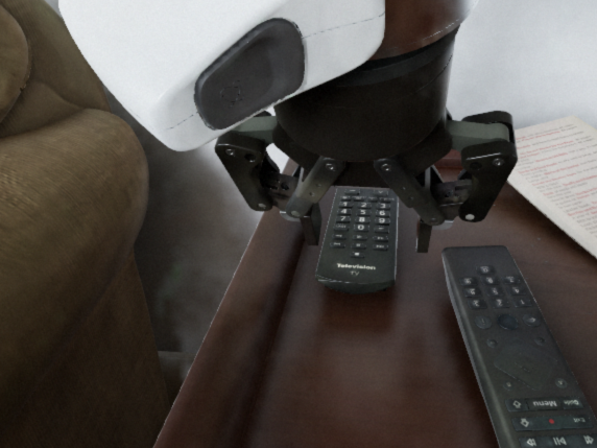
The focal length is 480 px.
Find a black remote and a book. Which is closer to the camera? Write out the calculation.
Black remote: pixel (364, 215), depth ≈ 36.2 cm
Book: pixel (572, 184), depth ≈ 40.6 cm
Comparison: 36.2 < 40.6
Answer: black remote
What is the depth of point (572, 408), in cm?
22.5
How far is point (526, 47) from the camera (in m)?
0.55
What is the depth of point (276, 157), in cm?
65.6
